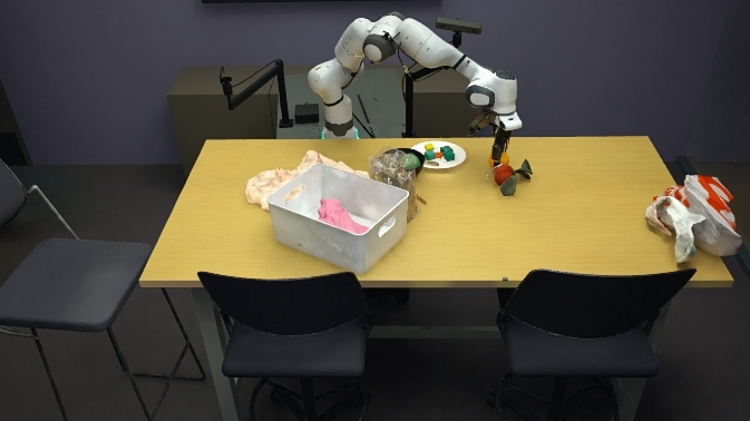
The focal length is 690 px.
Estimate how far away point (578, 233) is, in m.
2.276
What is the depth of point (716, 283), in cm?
207.6
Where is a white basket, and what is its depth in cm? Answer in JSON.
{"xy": [317, 180], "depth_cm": 239.0}
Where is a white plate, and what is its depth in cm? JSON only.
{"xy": [458, 159], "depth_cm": 265.6}
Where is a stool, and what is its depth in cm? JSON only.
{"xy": [86, 275], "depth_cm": 252.1}
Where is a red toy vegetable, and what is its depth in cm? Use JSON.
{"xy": [503, 173], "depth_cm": 247.0}
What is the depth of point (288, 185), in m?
2.263
